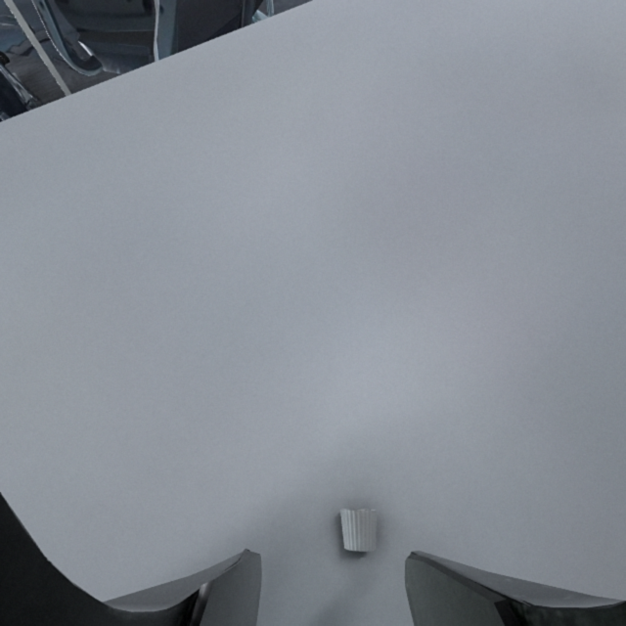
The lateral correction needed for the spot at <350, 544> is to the right.
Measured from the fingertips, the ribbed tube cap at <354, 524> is 6 centimeters away.
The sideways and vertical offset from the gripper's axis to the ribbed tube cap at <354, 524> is 1 centimeter right and 3 centimeters down.
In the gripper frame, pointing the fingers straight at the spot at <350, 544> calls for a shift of 1 centimeter right and 4 centimeters down.
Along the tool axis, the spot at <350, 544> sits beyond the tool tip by 4 centimeters.
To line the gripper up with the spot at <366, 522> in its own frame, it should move 2 centimeters right and 3 centimeters down.
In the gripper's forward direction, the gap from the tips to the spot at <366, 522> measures 4 centimeters.
